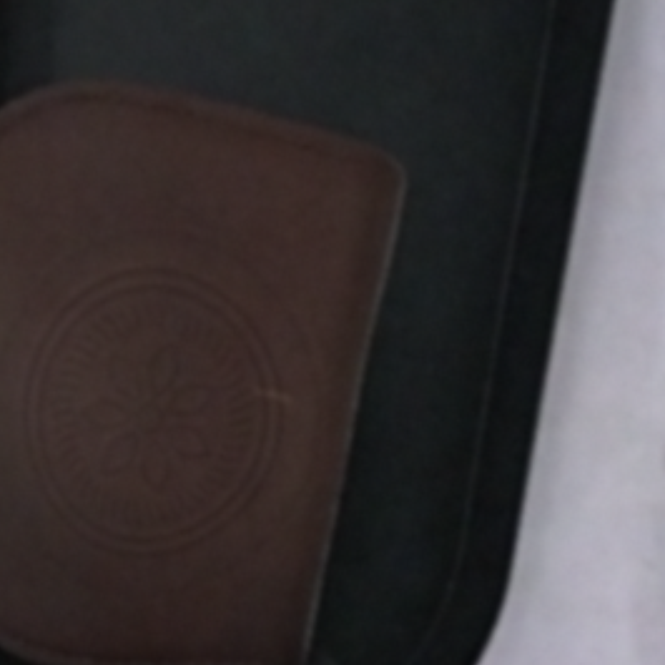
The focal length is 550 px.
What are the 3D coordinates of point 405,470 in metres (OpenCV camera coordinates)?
(0.020, 0.042, 0.166)

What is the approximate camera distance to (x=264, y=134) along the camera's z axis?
0.360ft

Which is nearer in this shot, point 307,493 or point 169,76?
point 307,493

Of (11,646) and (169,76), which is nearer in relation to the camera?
(11,646)

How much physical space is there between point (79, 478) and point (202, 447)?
0.93 inches

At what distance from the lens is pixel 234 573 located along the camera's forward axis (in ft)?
0.310

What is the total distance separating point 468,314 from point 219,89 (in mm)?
92

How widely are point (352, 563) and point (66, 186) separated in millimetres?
122

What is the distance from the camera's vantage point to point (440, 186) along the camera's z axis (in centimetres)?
18.2

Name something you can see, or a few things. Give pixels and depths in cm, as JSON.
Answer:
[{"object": "brown leather wallet", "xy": [159, 377], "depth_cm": 9.7}]

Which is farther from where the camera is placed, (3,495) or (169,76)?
(169,76)

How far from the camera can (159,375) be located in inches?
3.84

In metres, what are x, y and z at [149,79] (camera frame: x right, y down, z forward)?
(-0.054, -0.066, 0.176)

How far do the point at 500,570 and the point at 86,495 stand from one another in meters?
0.104

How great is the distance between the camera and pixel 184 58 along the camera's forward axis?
179 mm

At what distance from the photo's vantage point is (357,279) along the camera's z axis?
0.358ft

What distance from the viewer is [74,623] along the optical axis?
8.7cm

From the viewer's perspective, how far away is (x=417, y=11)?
0.190 metres
